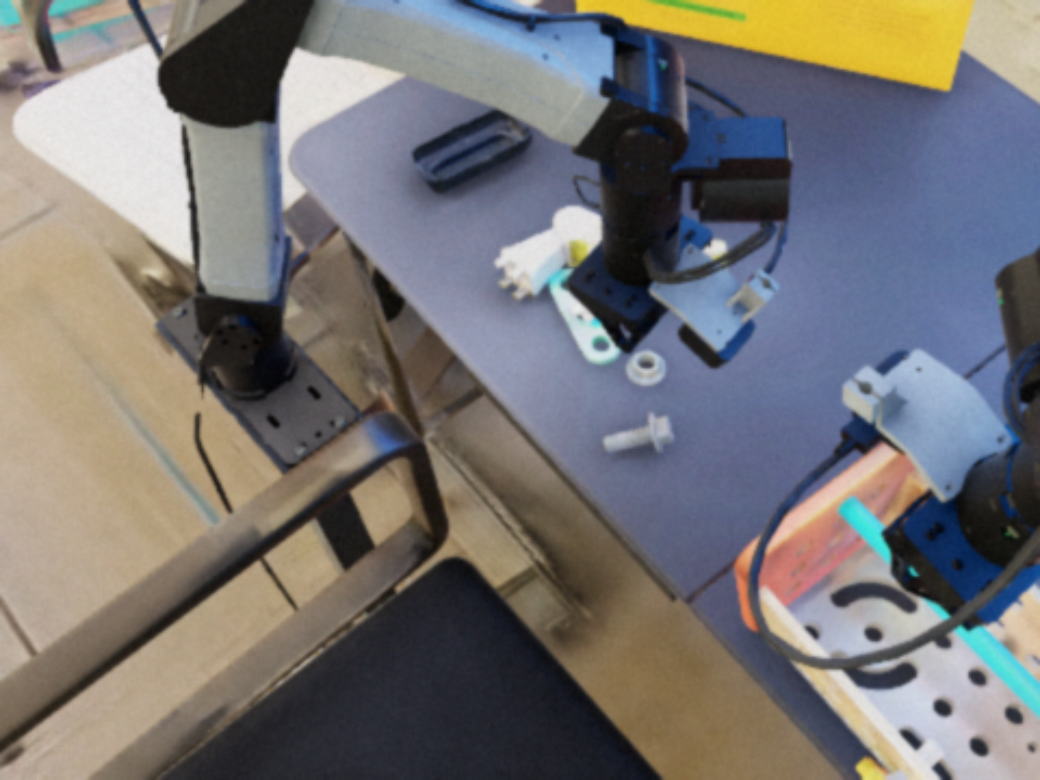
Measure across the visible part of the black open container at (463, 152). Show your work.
Real size ≈ 10.8 cm
Edge pixels: (420, 175), (519, 125)
Apparent size = sqrt((519 - 420)^2 + (175 - 125)^2) = 111 px
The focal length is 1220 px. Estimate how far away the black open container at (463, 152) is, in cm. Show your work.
Depth = focal length * real size / apparent size = 1220 * 10.8 / 111 = 118.7 cm
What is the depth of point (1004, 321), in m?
0.565
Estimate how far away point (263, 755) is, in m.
1.006
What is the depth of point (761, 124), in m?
0.804
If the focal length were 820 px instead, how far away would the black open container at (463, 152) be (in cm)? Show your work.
Depth = focal length * real size / apparent size = 820 * 10.8 / 111 = 79.8 cm
